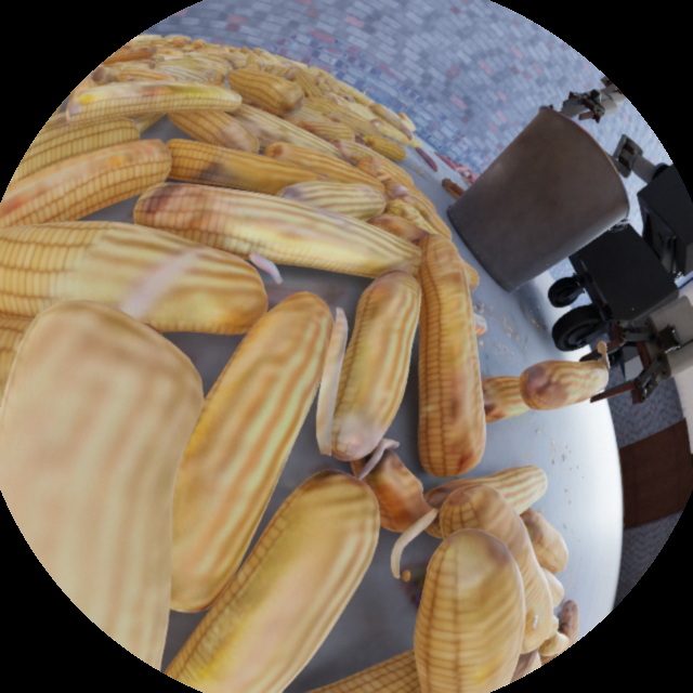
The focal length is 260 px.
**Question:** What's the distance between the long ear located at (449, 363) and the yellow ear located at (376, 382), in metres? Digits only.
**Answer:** 0.066

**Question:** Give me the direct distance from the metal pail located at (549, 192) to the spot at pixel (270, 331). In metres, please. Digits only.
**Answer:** 0.503

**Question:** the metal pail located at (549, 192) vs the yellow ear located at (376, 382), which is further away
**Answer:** metal pail

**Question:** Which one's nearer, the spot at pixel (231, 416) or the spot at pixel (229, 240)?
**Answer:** spot at pixel (231, 416)

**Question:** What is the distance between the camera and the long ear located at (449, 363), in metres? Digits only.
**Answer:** 0.162

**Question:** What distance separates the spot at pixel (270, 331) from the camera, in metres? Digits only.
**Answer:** 0.105

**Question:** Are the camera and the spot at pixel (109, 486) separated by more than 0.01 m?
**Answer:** Yes

